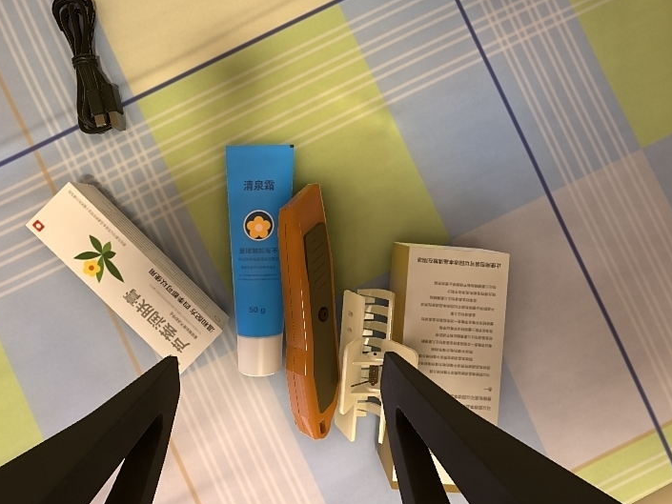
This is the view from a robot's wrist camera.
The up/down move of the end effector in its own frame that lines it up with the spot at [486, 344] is 6.3 centimeters down.
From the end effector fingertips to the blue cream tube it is 11.9 centimeters.
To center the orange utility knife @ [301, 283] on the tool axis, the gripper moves 1.0 centimeters right and 2.7 centimeters down.
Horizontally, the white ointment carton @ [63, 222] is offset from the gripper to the left.
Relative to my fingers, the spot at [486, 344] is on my right.
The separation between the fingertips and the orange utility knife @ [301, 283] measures 9.9 centimeters.
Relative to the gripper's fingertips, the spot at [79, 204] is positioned 12.0 centimeters left, 1.5 centimeters up and 11.4 centimeters forward.
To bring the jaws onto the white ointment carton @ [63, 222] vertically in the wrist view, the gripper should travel 0.5 centimeters up.
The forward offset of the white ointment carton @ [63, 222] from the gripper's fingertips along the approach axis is 11.0 centimeters.
